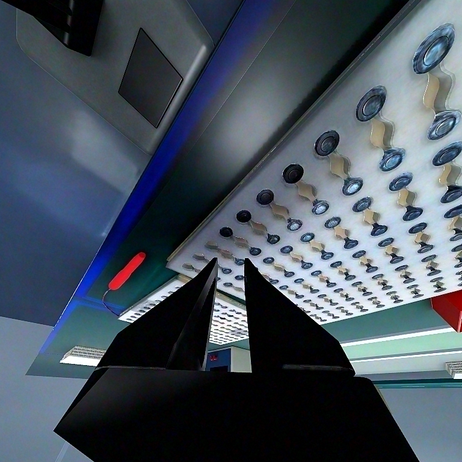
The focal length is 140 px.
**Question:** side-to-side offset of the round metallic cylinder near [454, 147] from fingertips
**Answer:** 5.1 inches to the right

**Question:** Where do I need to move, side to side and up and down, to be pointing at the white rectangular slab near [397, 120]?
**Answer:** 3.5 inches to the right; 3.7 inches up

**Question:** Sideways and up-down adjustment to point the claw at pixel [396, 293]?
**Answer:** 8.8 inches to the right; 3.4 inches down

**Question:** By how much should the gripper move forward to bring its tips level with the white rectangular slab near [397, 120]?
**Answer:** 0.3 inches

**Question:** Relative to my fingertips, how far to the side is the round metallic disc near [365, 108]?
**Answer:** 2.6 inches to the right

**Question:** Alignment to pixel [360, 176], two components please: lateral and vertical.
**Answer:** 3.3 inches to the right; 2.6 inches up

